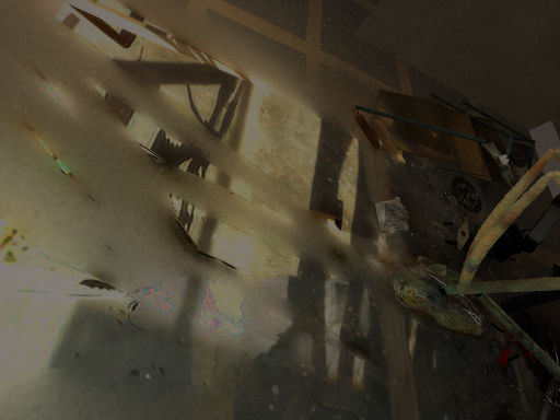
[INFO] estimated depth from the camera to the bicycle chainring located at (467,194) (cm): 215
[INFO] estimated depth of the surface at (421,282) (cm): 155
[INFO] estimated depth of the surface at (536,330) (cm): 178
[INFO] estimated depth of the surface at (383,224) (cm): 171
